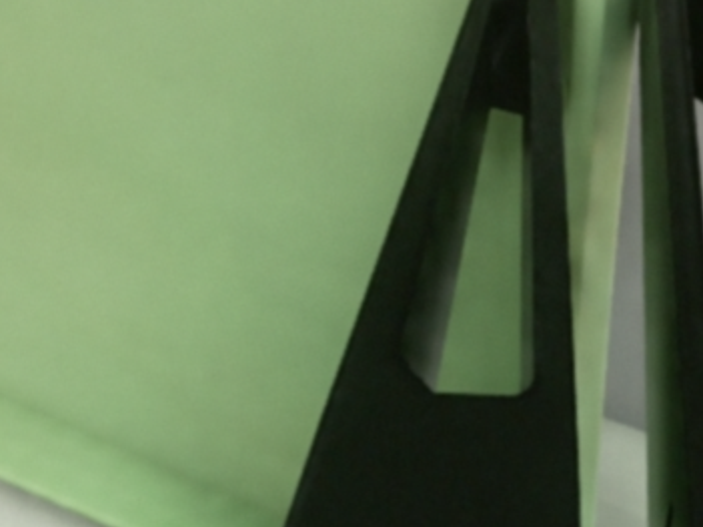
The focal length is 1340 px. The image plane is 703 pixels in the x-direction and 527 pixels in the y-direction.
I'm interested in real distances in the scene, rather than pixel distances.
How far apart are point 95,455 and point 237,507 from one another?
0.032 meters

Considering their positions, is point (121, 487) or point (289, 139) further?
point (121, 487)

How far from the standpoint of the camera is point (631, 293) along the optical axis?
22.2cm

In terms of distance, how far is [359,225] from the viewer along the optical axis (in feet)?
0.554

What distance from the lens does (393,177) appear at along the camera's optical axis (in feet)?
0.523

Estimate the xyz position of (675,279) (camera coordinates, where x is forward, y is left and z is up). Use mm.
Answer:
(83, -20, -1)

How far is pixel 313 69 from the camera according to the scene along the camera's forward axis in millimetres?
154

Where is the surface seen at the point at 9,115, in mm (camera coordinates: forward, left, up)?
(192, 48, 21)

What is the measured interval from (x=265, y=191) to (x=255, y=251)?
0.013 m

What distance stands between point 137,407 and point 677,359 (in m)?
0.168

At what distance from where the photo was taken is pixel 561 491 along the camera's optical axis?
2.86 inches

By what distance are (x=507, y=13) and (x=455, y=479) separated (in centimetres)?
5.1

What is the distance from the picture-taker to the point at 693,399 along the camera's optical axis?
75mm

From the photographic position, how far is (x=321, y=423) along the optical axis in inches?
3.04

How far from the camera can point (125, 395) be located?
23.5 cm

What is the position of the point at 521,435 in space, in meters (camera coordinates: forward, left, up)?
(0.076, -0.010, -0.010)

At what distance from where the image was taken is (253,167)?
0.172 meters

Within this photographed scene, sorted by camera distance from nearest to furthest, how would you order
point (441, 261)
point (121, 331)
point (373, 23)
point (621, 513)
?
1. point (441, 261)
2. point (373, 23)
3. point (121, 331)
4. point (621, 513)

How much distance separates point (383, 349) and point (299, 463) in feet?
0.467

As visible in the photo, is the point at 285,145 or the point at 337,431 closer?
the point at 337,431

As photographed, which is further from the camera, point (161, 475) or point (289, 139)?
point (161, 475)

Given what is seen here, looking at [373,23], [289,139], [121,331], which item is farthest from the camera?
[121,331]

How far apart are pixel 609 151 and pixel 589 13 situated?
0.070 ft
